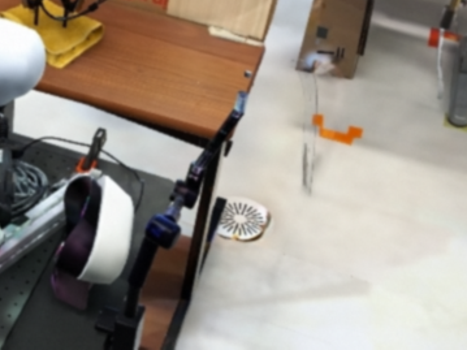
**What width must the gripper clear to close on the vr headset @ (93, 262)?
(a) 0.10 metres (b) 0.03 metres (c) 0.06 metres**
a

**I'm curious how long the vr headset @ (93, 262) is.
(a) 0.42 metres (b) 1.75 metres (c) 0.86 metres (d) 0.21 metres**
d

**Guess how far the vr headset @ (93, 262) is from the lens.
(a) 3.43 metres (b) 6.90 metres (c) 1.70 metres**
c

